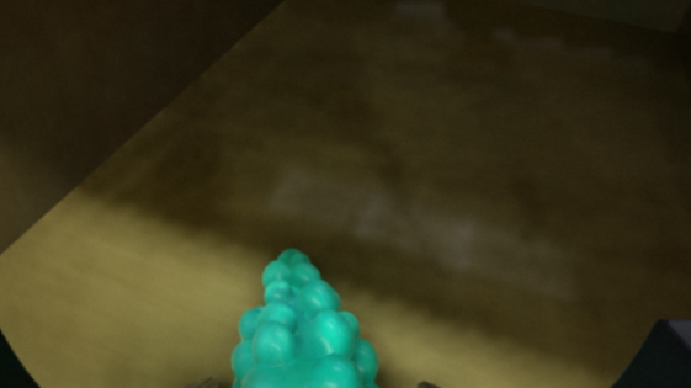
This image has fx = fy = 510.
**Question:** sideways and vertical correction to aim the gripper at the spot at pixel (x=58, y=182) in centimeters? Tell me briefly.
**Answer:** Just 10.7 centimeters left and 2.8 centimeters up.

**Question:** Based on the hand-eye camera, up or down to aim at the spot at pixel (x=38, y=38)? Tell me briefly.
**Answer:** Move up in the image.

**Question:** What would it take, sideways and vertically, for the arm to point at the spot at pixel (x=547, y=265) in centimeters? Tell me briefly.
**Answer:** 8.8 centimeters right and 0.6 centimeters up.

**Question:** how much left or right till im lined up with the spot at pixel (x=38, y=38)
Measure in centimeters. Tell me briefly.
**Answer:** 10.0 centimeters left or so.

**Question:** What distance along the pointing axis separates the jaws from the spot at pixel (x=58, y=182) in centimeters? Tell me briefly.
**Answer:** Approximately 7.7 centimeters.

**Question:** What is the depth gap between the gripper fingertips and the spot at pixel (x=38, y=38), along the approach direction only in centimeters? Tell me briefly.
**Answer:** About 7.3 centimeters, forward only.

